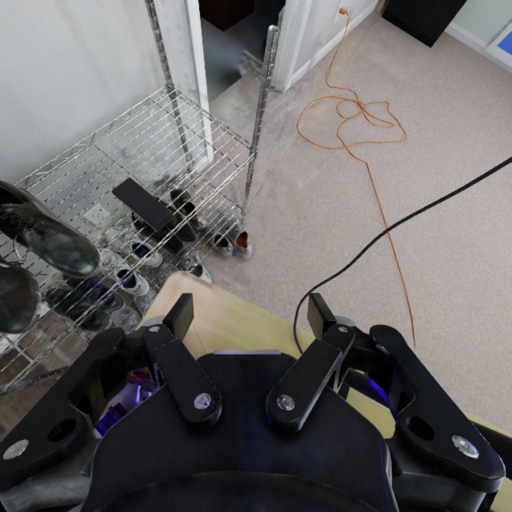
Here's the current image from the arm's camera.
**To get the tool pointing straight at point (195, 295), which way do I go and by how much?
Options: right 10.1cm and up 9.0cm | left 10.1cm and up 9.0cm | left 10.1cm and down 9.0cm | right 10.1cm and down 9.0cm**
left 10.1cm and down 9.0cm

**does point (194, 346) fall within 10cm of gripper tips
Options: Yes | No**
No

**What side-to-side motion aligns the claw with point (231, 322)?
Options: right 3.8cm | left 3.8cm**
left 3.8cm

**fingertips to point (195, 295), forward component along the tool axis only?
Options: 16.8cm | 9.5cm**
16.8cm

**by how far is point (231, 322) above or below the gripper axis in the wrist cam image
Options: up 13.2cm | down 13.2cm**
down 13.2cm

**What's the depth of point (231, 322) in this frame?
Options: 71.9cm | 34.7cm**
34.7cm

